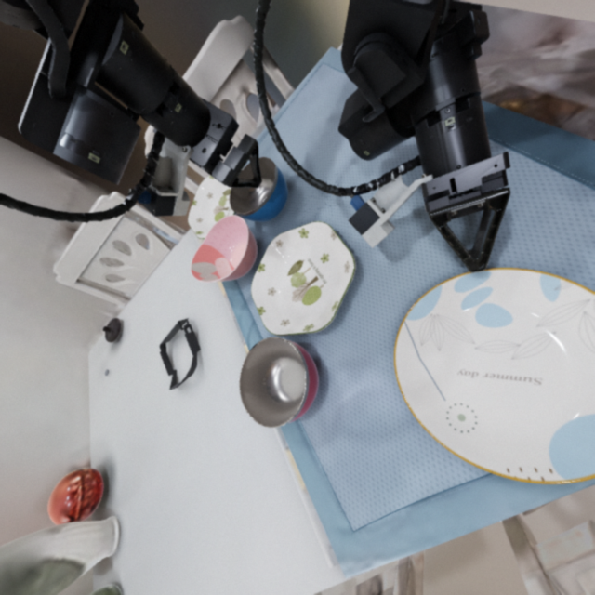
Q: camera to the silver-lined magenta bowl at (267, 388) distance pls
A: The silver-lined magenta bowl at (267, 388) sits about 41.5 centimeters away.
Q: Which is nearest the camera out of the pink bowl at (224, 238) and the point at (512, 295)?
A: The closer one is the point at (512, 295).
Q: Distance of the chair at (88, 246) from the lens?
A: Roughly 76.9 centimeters.
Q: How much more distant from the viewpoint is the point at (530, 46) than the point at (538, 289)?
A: The point at (530, 46) is 8.3 centimeters farther back.
